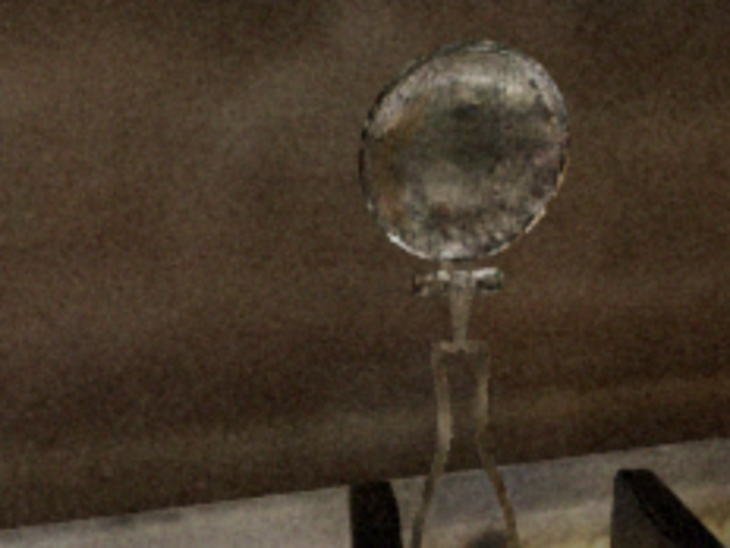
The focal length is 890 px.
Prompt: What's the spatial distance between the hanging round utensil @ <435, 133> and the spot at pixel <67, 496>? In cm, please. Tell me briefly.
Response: That's roughly 12.2 cm.

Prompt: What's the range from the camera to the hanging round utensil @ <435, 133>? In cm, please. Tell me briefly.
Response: About 18.6 cm from the camera.

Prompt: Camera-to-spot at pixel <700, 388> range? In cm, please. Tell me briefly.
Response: Approximately 28.2 cm.

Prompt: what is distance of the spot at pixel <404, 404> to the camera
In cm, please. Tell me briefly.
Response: Roughly 24.5 cm.

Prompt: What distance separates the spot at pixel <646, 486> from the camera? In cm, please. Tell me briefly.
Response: It's about 15.2 cm away.

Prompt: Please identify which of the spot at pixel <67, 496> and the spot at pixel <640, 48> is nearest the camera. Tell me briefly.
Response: Should be the spot at pixel <67, 496>.

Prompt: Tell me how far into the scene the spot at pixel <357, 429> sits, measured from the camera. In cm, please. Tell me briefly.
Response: Roughly 23.9 cm.

